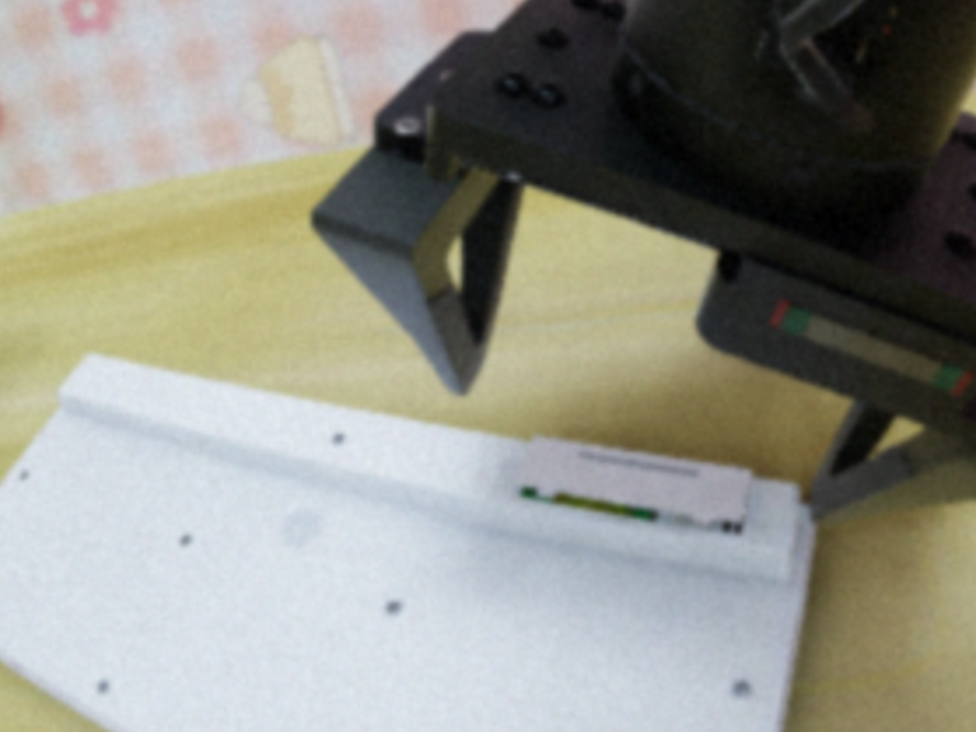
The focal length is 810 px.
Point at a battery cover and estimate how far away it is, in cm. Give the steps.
Pixel: (582, 464)
Endpoints: (521, 463), (744, 500)
Size in pixels = sqrt((744 - 521)^2 + (500 - 463)^2) = 226 px
Real size ≈ 6.0 cm
Depth = focal length * real size / size in pixels = 810 * 6.0 / 226 = 21.5 cm
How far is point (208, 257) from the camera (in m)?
0.36
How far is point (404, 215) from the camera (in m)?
0.14
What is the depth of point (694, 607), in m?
0.20
